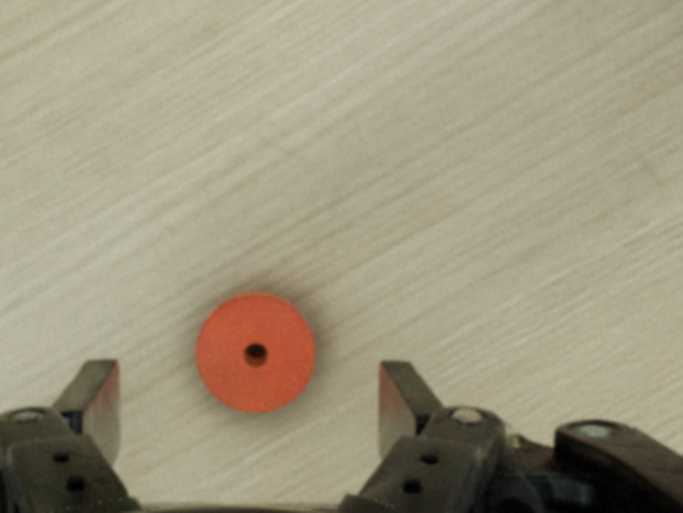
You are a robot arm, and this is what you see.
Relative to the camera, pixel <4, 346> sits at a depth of 24 centimeters.
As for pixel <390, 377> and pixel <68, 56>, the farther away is pixel <68, 56>.
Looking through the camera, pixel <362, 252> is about 25 centimeters away.
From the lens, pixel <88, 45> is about 23 centimeters away.
